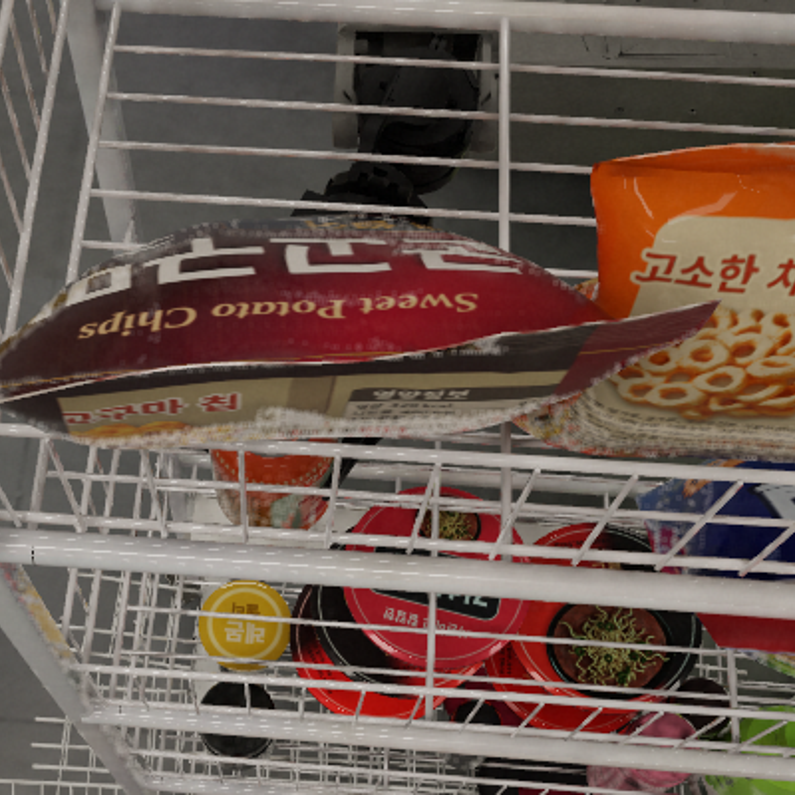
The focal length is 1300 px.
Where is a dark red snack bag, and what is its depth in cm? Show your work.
Pixel: (515, 340)
Opposite edges: (2, 343), (715, 308)
Apparent size = sqrt((715 - 2)^2 + (343 - 308)^2) = 714 px
Real size: about 15.1 cm
Depth = focal length * real size / apparent size = 1300 * 15.1 / 714 = 27.5 cm
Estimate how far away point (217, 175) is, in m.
1.61
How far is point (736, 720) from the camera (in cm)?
68.4
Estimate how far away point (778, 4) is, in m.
1.39
